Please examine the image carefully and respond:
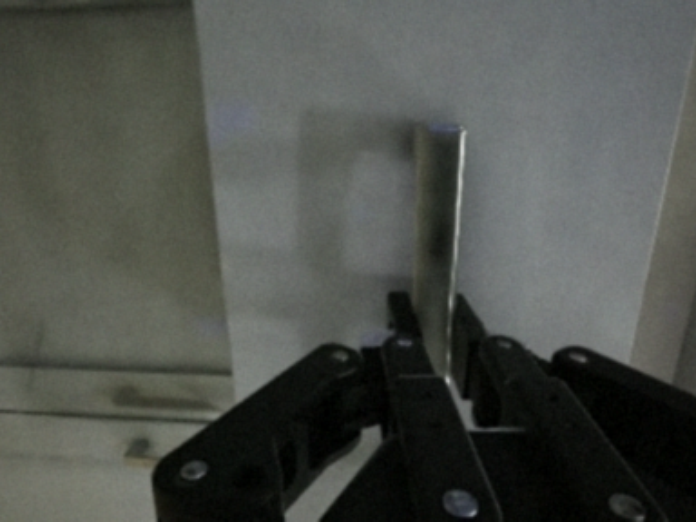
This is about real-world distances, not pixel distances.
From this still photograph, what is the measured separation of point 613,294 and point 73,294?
1.618 ft

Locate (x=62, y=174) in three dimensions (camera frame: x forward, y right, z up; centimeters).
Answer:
(43.1, -27.6, 8.3)

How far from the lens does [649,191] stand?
15.9 centimetres

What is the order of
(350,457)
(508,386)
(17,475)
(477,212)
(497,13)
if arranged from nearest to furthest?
(508,386), (497,13), (477,212), (350,457), (17,475)

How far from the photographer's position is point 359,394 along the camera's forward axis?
118mm

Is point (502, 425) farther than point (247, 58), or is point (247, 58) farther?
point (247, 58)

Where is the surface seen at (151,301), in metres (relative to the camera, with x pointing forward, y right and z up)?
(0.467, -0.205, -0.042)

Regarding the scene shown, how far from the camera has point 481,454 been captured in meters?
0.088

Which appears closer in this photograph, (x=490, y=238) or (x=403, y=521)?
(x=403, y=521)

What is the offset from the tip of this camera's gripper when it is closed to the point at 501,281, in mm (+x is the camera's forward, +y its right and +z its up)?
(4, 31, 13)

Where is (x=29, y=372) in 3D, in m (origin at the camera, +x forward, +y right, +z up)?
(0.499, -0.356, -0.125)

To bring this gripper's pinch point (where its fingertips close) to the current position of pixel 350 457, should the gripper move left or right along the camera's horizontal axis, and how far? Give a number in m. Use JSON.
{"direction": "left", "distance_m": 0.027}

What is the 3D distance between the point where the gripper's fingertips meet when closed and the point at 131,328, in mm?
407

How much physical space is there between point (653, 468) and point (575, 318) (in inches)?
3.11

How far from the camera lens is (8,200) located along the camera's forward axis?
0.444 m

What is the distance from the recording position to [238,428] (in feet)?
0.297

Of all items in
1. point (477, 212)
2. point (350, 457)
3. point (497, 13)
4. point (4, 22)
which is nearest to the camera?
point (497, 13)

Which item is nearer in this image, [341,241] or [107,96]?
[341,241]

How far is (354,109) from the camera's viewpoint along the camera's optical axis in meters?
0.159

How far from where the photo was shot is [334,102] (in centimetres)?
15.9

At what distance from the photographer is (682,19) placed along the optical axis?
142 mm

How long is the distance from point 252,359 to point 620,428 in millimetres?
136

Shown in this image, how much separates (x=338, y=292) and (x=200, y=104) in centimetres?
29.5

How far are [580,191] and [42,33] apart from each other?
1.491 feet

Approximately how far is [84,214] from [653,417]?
481 mm

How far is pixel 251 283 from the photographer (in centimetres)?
18.3

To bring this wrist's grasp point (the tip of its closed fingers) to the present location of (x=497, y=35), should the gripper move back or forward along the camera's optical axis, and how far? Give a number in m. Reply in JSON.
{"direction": "back", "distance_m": 0.023}
